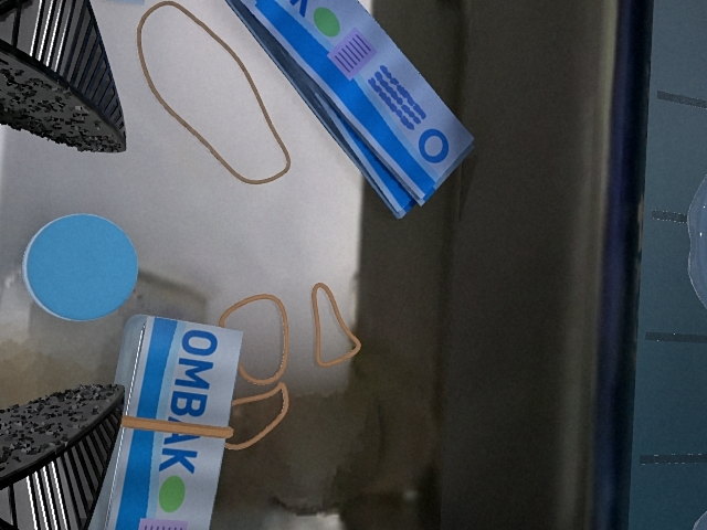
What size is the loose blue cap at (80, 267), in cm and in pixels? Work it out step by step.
True size ≈ 3.3 cm
Edge pixels: (22, 267), (138, 267)
Size in pixels = 138 − 22 = 116 px
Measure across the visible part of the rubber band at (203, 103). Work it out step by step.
True size ≈ 3.1 cm
Edge pixels: (182, 125), (243, 64)
Size in pixels = √((243 − 182)² + (125 − 64)²) = 86 px
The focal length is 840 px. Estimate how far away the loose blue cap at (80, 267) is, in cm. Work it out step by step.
Depth = focal length × true size / size in pixels = 840 × 3.3 / 116 = 23.9 cm
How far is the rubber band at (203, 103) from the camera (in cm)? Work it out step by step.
Depth = focal length × true size / size in pixels = 840 × 3.1 / 86 = 30.3 cm
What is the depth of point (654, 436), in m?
0.260
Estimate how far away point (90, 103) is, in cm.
16.3
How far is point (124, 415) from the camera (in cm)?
23.9
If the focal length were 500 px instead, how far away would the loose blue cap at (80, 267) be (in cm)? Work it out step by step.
Depth = focal length × true size / size in pixels = 500 × 3.3 / 116 = 14.2 cm
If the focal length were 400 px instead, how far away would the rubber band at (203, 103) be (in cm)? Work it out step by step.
Depth = focal length × true size / size in pixels = 400 × 3.1 / 86 = 14.4 cm
